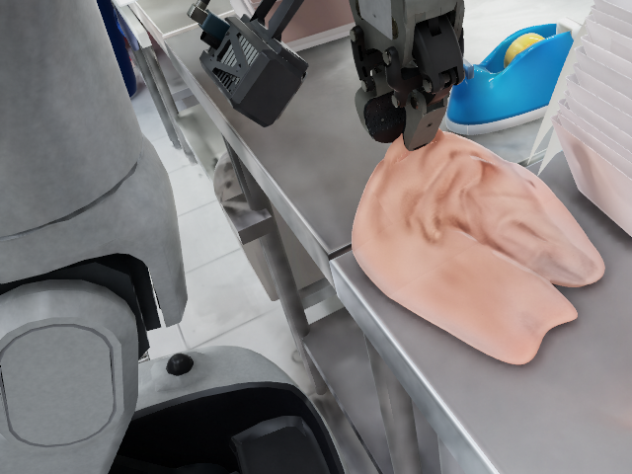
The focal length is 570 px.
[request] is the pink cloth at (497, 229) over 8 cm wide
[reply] yes
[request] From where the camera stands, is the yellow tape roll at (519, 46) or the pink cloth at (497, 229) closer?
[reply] The pink cloth is in front.
